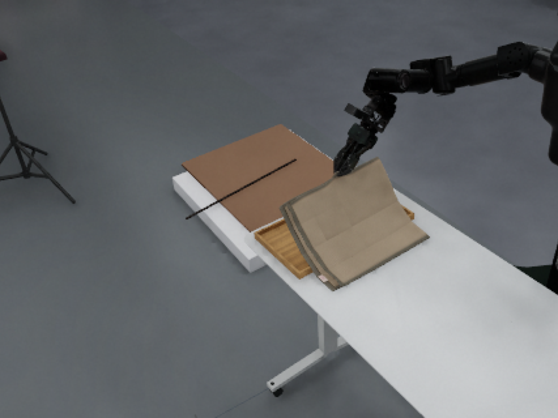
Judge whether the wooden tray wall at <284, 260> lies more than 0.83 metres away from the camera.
Yes
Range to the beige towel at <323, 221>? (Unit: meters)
2.00 metres
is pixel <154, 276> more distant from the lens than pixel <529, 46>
Yes
